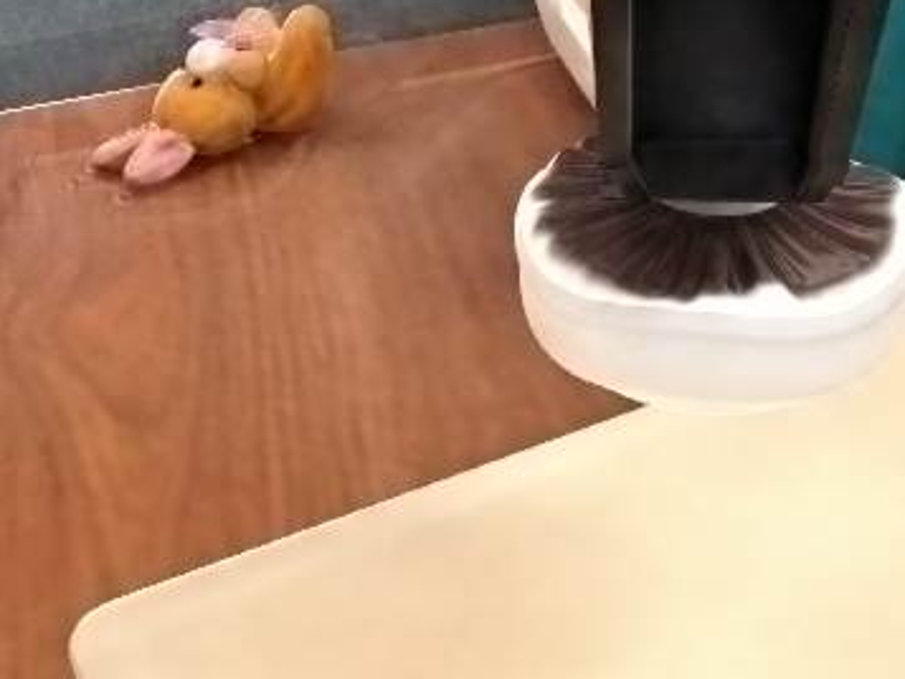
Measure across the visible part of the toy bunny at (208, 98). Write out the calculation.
Physical size ≈ 3.6 cm
Edge pixels: (190, 48), (228, 149)
Size in pixels = √((228 - 190)² + (149 - 48)²) = 108 px
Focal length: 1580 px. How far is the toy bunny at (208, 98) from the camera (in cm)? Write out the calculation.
Distance from the camera = focal length · physical size / size in pixels = 1580 · 3.6 / 108 = 52.7 cm
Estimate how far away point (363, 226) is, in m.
0.498
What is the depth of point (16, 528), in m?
0.398
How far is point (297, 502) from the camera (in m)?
0.394
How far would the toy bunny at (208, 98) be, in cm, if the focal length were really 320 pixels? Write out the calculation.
Distance from the camera = focal length · physical size / size in pixels = 320 · 3.6 / 108 = 10.7 cm
